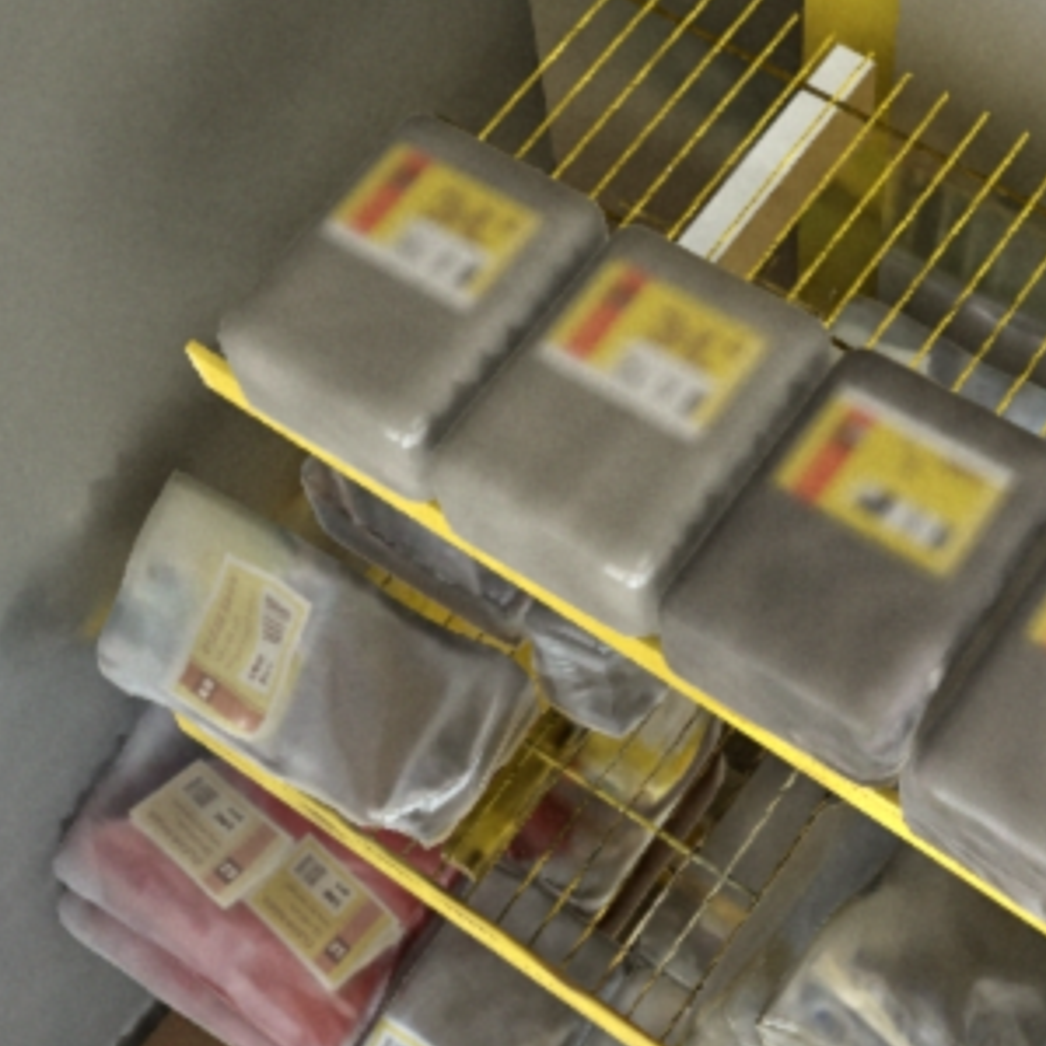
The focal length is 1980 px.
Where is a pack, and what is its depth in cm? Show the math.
Position in the image: (243, 589)
Edges: (126, 566), (492, 773)
Apparent size = sqrt((492 - 126)^2 + (773 - 566)^2) = 420 px
Actual size: about 25.4 cm
Distance = focal length * actual size / apparent size = 1980 * 25.4 / 420 = 119.7 cm
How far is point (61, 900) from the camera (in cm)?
140.0
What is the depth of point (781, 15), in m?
1.207
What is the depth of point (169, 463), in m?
1.266
